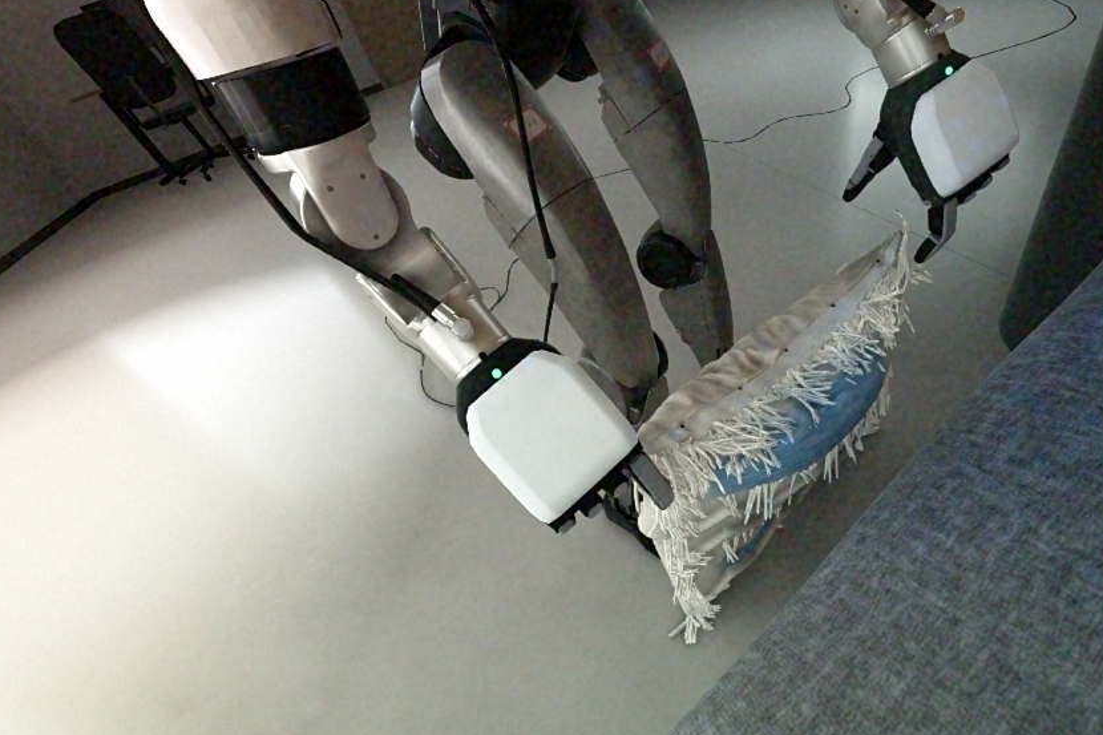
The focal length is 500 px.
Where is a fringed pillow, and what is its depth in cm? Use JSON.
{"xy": [795, 390], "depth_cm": 47.2}
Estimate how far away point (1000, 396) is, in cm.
36.0
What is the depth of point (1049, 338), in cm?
38.6
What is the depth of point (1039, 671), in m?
0.24
